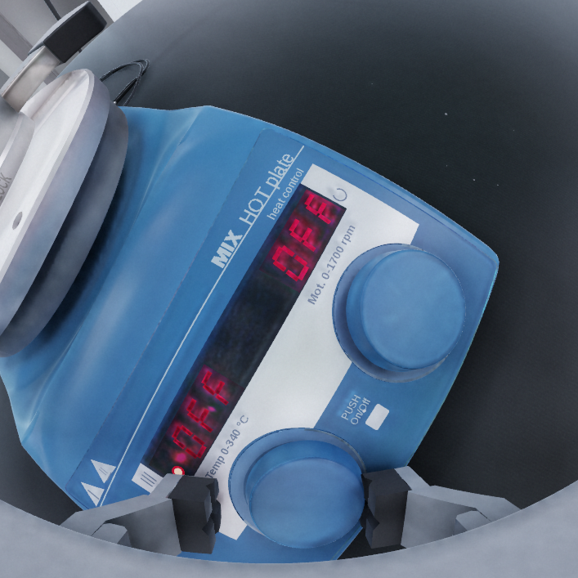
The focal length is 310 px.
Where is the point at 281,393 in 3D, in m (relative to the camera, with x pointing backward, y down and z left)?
(-0.085, 0.030, 0.002)

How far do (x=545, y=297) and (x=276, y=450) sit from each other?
130 mm

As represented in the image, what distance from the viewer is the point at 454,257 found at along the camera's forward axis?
92mm

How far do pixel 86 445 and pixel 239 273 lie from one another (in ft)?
0.257

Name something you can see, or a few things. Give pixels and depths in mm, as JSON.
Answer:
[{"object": "silver metal heating block", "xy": [66, 114], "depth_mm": 79}]

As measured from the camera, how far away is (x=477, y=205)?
129mm

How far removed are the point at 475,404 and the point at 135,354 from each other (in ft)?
0.418

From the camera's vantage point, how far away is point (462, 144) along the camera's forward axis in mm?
139

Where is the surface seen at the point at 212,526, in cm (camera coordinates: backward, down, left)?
(-6.4, 6.3, 2.0)

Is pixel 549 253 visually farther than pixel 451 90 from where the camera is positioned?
No

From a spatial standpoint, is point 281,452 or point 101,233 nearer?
point 281,452

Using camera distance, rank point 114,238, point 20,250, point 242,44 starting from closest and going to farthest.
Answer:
point 20,250, point 114,238, point 242,44

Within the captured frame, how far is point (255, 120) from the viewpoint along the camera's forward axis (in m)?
0.098

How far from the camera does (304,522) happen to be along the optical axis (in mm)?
69

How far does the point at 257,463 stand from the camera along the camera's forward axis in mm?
80

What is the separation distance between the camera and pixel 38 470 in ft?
0.486

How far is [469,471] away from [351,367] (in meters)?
0.078

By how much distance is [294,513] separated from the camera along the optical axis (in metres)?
0.070
